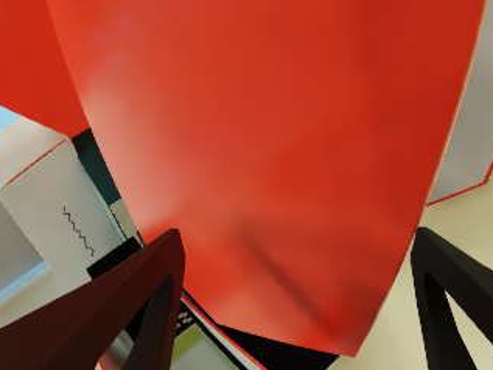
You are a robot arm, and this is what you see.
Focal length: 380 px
> Lateral shift needed to align the end effector with the spot at (42, 20)? Answer in a sentence.
The lateral offset of the spot at (42, 20) from the gripper fingertips is 243 millimetres left.
> tool tip to the spot at (201, 122), distance please
Answer in a sentence.
Measured from the fingertips, the spot at (201, 122) is 48 millimetres away.
> Compute the up-down displacement of the spot at (42, 20) from the gripper's pointing axis in the tool frame. Answer in a sentence.
In the gripper frame, the spot at (42, 20)'s up/down displacement from the approach line is 49 millimetres up.
> Measured only along the gripper's pointing direction, how far away from the fingertips is the spot at (42, 20)? Answer in a sentence.
Along the gripper's pointing direction, the spot at (42, 20) lies ahead of the fingertips by 234 millimetres.
